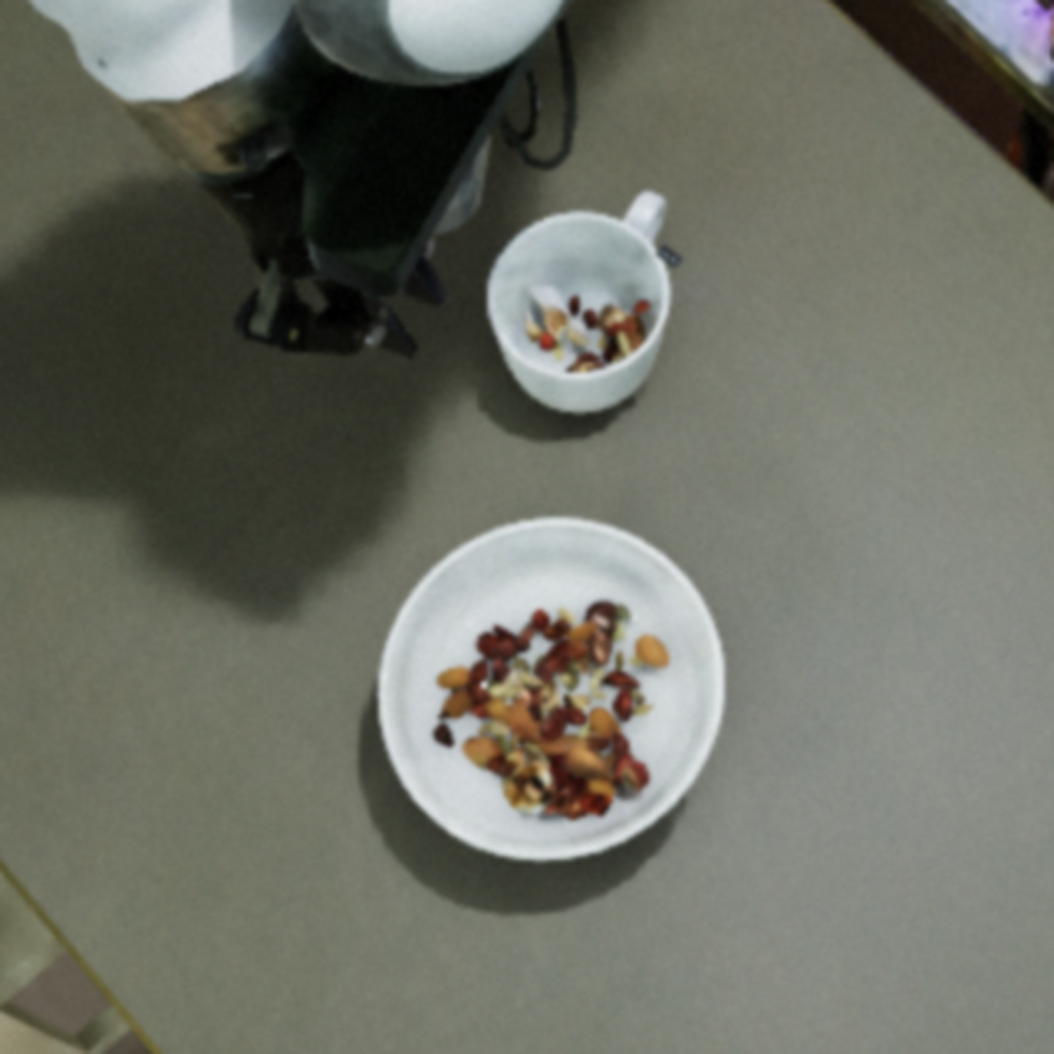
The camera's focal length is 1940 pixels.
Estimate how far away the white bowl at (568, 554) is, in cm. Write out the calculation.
Real span ≈ 16.4 cm
Edges: (378, 688), (724, 688)
Span in the image = 724 − 378 = 346 px
Distance = focal length × real span ÷ span in the image = 1940 × 16.4 ÷ 346 = 92.0 cm
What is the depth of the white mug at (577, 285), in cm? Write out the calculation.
Real span ≈ 10.0 cm
Edges: (574, 214), (583, 411)
Span in the image = √((583 − 574)² + (411 − 214)²) = 197 px
Distance = focal length × real span ÷ span in the image = 1940 × 10.0 ÷ 197 = 98.5 cm
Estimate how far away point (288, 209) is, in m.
0.771
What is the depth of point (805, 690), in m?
0.986
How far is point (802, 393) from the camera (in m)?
1.034
